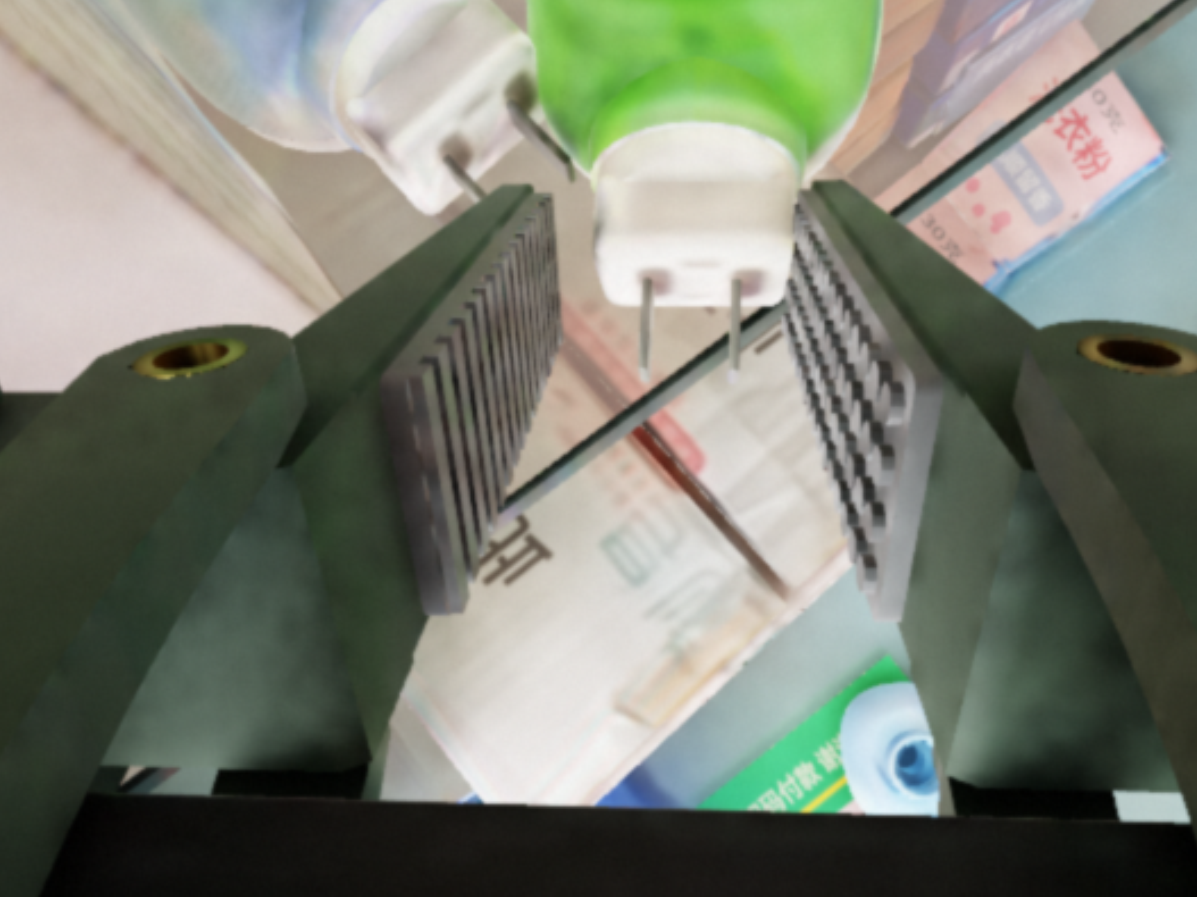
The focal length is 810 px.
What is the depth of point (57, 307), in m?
0.08
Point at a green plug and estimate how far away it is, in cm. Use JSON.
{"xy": [687, 42], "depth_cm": 10.4}
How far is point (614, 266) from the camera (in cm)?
11.1
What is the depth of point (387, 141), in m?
0.11
